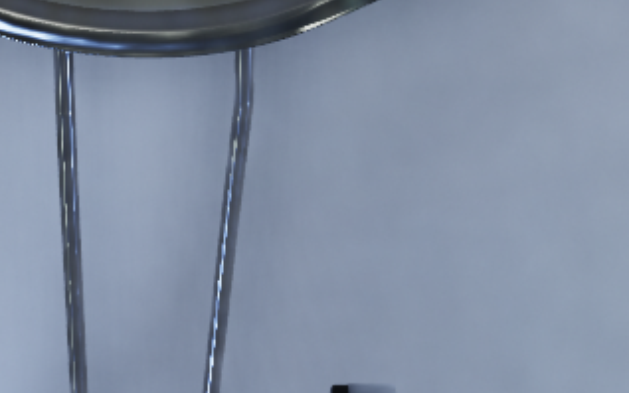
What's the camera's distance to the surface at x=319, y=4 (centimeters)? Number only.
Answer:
18.7
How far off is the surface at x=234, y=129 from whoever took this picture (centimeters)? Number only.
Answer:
19.8
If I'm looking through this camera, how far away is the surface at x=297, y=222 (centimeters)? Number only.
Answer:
23.5
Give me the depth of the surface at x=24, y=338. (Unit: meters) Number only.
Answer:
0.244
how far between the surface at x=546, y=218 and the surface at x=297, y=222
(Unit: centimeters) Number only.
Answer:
3.3
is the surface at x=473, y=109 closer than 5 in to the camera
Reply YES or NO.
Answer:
NO
